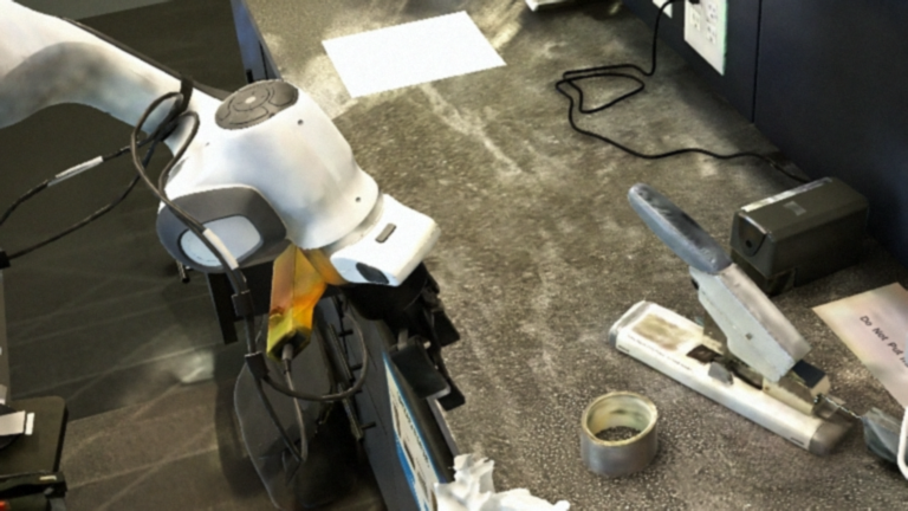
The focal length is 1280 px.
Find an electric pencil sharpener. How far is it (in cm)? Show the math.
Pixel: (835, 217)
Endpoints: (784, 191), (818, 279)
Span in the image = √((818 - 784)² + (279 - 191)²) = 94 px
True span ≈ 11.8 cm
Distance from the camera = focal length × true span / span in the image = 1280 × 11.8 / 94 = 160.7 cm
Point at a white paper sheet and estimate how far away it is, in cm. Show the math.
Pixel: (429, 46)
Endpoints: (336, 69), (484, 37)
Span in the image = √((484 - 336)² + (69 - 37)²) = 151 px
True span ≈ 26.3 cm
Distance from the camera = focal length × true span / span in the image = 1280 × 26.3 / 151 = 222.9 cm
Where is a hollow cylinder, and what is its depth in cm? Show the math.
Pixel: (616, 411)
Endpoints: (618, 391), (618, 476)
Span in the image = 476 - 391 = 85 px
True span ≈ 9.4 cm
Distance from the camera = focal length × true span / span in the image = 1280 × 9.4 / 85 = 141.6 cm
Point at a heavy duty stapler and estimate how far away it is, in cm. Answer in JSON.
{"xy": [746, 367], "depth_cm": 143.8}
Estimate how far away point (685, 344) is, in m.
1.508
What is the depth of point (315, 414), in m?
2.396
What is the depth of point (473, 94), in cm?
207.6
